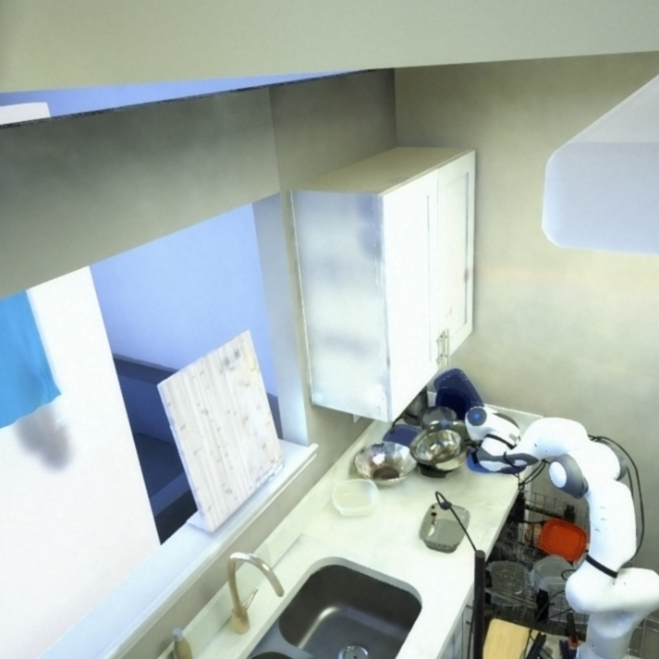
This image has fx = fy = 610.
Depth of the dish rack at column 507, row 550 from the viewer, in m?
2.52 m, roughly.

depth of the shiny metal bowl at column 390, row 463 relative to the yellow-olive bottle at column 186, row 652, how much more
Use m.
0.89 m.

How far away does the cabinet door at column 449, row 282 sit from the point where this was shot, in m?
2.34 m or so.

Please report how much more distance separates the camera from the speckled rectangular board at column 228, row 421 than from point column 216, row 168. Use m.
Roughly 0.31 m farther from the camera.

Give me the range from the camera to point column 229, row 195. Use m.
Roughly 1.68 m.

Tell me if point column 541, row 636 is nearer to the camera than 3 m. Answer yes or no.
Yes

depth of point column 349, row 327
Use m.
Roughly 1.99 m from the viewpoint.

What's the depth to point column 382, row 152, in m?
I'd estimate 2.40 m.

